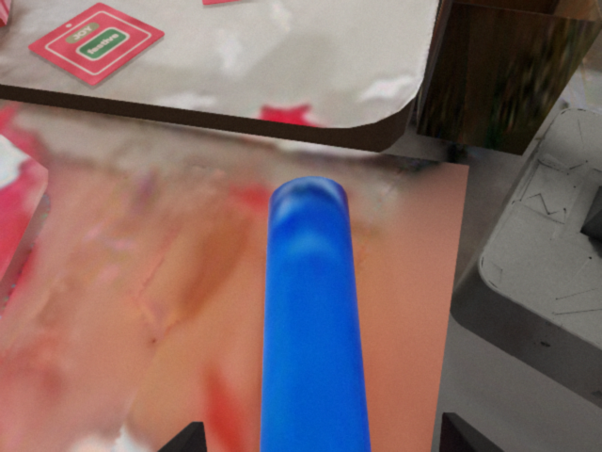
(1) How far is the blue cylinder displaced sideways from the gripper fingers? Give it in cm. Digits only. Use signs: + is right.
Solution: -0.5
(2) gripper-frame offset to the point at (284, 326)? Give it in cm. Digits only. Positive means right and up and forward.
Solution: -1.0, +2.5, +1.2
(3) sideways + vertical offset from gripper axis to the point at (275, 344)
Give it in cm. Digits only. Count right and up as positive.
Solution: -1.3, +2.0
(4) Measured only along the gripper's pointing direction, how far away from the fingertips is the blue cylinder? Give it in cm. Digits only.
Solution: 2.4
(5) distance left right from fingers to the point at (277, 303)? Give it in cm. Digits only. Count right as positive.
Solution: -1.3
(6) which way in the cam pic up or down so the jaws face the blue cylinder
Solution: up
